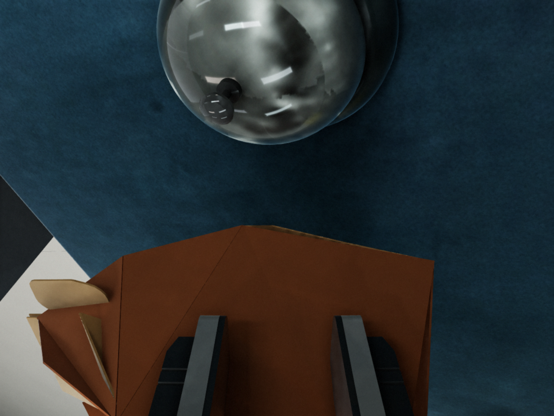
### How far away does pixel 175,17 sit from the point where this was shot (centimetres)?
14.4 centimetres

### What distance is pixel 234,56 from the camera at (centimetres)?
13.9 centimetres

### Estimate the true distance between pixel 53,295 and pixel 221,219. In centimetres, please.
10.0 centimetres

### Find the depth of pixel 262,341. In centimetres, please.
14.5 centimetres

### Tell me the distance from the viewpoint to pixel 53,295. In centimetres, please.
17.0 centimetres

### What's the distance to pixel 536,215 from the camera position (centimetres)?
19.4 centimetres

